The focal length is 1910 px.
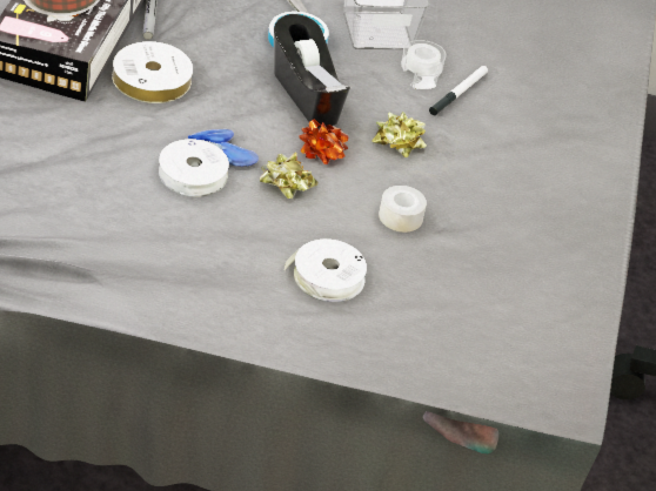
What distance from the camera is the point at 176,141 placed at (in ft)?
7.515

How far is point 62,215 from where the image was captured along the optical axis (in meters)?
2.198

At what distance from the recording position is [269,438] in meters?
2.143

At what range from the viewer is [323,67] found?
239.0 centimetres

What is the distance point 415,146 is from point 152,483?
20.71 inches

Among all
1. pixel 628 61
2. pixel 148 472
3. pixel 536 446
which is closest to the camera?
pixel 536 446

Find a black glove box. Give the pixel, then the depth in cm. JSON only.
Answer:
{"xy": [60, 44], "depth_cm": 233.7}

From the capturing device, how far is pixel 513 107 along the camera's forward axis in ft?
8.081

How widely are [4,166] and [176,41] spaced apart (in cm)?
32.9

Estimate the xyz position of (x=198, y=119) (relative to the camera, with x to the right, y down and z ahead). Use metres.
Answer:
(-0.161, -0.156, 2.361)

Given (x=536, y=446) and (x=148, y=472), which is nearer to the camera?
(x=536, y=446)

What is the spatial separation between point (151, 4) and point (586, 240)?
0.657 meters

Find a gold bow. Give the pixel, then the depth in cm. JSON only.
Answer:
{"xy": [279, 172], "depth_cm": 226.0}

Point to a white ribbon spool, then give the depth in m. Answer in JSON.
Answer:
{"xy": [341, 264], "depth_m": 2.169}

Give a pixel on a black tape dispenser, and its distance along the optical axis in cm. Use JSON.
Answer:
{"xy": [318, 86], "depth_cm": 235.9}

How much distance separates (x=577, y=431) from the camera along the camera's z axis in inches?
81.03

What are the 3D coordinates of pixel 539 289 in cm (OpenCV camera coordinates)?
(24.6, 5.1, 221.5)

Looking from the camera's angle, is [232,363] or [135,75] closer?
[232,363]

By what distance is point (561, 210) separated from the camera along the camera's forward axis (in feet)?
7.627

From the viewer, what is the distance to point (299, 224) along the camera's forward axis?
2.242 m

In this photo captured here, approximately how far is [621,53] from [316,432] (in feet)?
2.528
